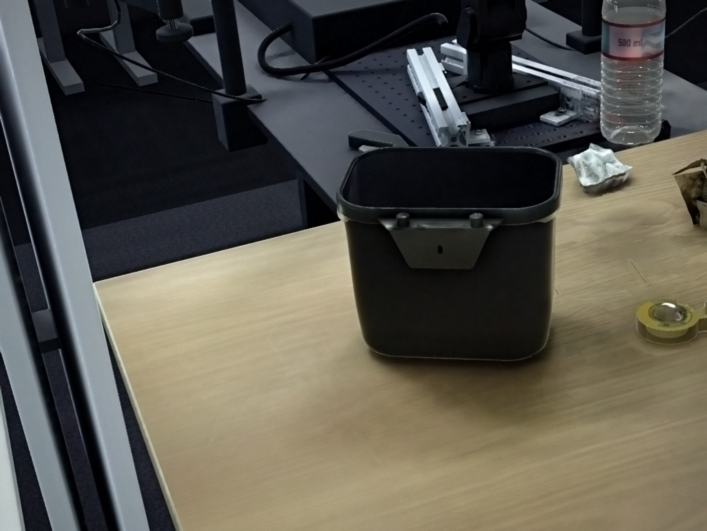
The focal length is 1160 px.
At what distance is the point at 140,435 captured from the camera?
228.3 centimetres

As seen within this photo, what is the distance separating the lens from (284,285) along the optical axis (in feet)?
3.942

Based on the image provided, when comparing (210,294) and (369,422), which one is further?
(210,294)

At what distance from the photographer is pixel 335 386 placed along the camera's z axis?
1035 mm

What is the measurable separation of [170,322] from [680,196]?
1.908 ft

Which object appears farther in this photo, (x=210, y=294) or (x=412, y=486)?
(x=210, y=294)

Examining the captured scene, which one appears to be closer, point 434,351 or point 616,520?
point 616,520

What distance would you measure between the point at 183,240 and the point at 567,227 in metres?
1.872

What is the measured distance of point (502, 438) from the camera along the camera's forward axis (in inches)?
37.34

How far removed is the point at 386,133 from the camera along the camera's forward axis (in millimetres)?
1565

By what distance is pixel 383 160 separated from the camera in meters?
1.076

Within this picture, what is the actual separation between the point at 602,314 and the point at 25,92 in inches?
28.86

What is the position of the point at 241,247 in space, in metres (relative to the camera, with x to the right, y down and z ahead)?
(-0.124, -0.020, 1.286)

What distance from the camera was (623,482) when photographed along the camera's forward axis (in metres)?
0.888

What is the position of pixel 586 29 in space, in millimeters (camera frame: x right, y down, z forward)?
(369, -374, 1833)

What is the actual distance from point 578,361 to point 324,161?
2.015 ft

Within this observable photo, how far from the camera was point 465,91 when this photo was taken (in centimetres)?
160.7

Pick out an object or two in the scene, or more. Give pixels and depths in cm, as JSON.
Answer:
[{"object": "crumpled white paper", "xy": [600, 168], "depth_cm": 131.7}, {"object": "clear plastic water bottle", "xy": [620, 101], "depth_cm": 120.5}, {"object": "small yellow tape roll", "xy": [659, 323], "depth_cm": 104.6}, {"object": "black landfill bin", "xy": [447, 258], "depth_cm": 96.0}]
